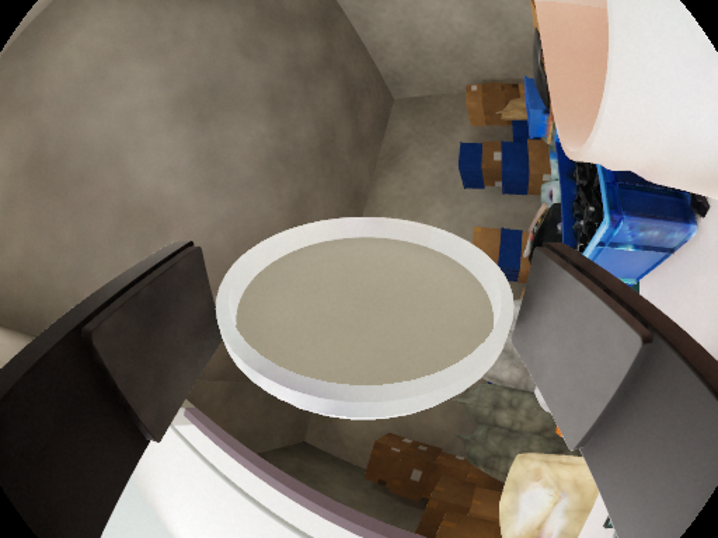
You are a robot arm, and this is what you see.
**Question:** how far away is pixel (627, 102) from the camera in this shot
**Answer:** 2.3 cm

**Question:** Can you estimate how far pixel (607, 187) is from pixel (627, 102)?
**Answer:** 29.5 cm

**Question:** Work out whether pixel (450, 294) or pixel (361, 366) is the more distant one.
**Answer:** pixel (450, 294)

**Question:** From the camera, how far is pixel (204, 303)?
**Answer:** 6.2 cm

